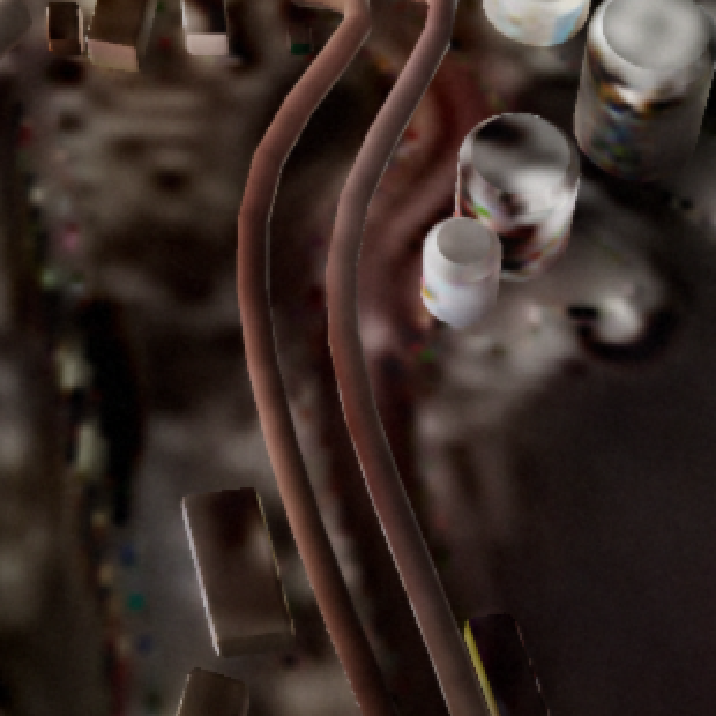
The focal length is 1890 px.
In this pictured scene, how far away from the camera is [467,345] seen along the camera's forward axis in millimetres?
111

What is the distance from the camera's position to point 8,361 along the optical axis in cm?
10.9

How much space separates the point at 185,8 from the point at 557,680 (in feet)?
0.161

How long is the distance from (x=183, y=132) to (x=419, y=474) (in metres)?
0.028

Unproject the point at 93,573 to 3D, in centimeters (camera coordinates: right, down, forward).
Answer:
(-1.4, 1.2, 10.2)

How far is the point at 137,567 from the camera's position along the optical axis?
0.103m

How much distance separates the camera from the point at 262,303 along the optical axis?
10.5 cm

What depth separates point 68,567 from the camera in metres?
0.102

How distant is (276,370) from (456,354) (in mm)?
13

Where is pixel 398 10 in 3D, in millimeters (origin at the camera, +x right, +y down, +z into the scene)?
(3, -23, 124)

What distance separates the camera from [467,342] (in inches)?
4.39

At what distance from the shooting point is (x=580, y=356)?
0.111m

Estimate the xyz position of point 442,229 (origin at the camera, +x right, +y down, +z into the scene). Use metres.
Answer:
(0.005, -0.007, 0.109)

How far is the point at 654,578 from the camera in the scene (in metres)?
0.104

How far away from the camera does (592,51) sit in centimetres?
11.2
